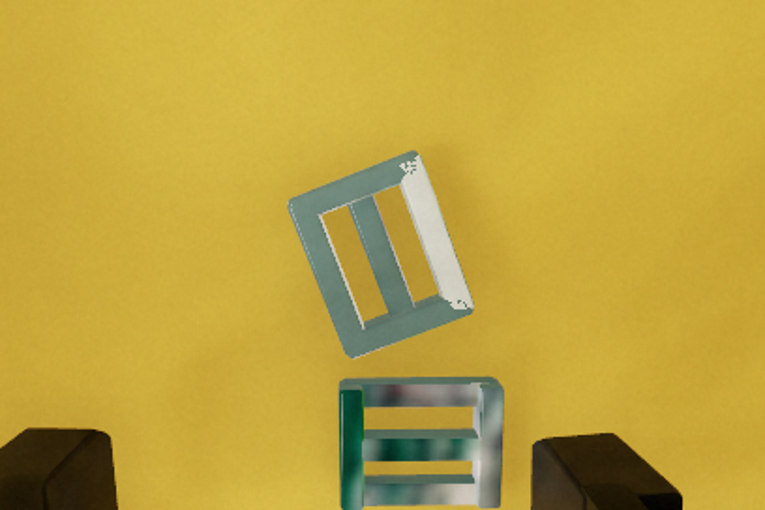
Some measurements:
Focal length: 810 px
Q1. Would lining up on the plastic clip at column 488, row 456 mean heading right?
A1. Yes.

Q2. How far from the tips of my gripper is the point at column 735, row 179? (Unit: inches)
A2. Straight-line range from the fingertips to the point at column 735, row 179: 2.4 in.

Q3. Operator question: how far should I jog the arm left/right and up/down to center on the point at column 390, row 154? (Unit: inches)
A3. The alignment correction needed for the point at column 390, row 154 in the gripper frame is 0.3 in to the right and 1.5 in up.

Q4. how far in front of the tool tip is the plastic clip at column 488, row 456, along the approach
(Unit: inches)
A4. To be level with the plastic clip at column 488, row 456, the gripper must still advance 0.4 in.

